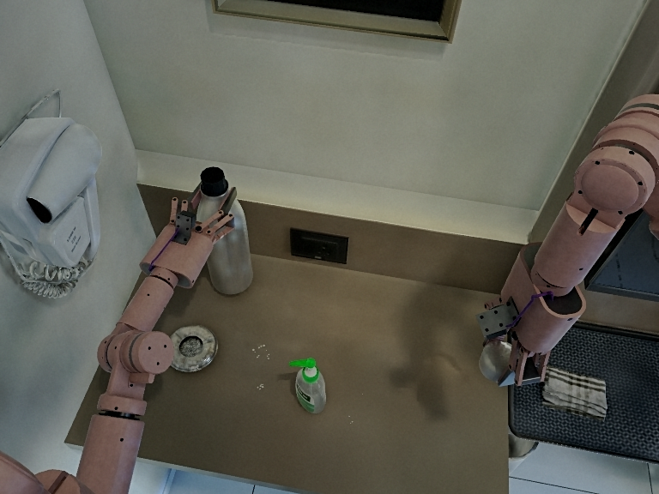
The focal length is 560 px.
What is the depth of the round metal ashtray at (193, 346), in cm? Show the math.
Actual span ≈ 9.7 cm
Edges: (193, 324), (194, 371)
Apparent span = √((194 - 193)² + (371 - 324)²) = 47 px
Distance = focal length · actual span / apparent span = 560 · 9.7 / 47 = 115.6 cm
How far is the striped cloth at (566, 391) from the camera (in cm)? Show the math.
Actual span ≈ 12.9 cm
Edges: (542, 385), (606, 401)
Apparent span = √((606 - 542)² + (401 - 385)²) = 66 px
Distance = focal length · actual span / apparent span = 560 · 12.9 / 66 = 109.5 cm
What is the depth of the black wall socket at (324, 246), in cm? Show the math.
Actual span ≈ 12.3 cm
Edges: (290, 240), (347, 250)
Apparent span = √((347 - 290)² + (250 - 240)²) = 58 px
Distance = focal length · actual span / apparent span = 560 · 12.3 / 58 = 118.8 cm
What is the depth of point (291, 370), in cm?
110.2
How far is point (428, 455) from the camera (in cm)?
101.3
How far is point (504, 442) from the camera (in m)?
1.030
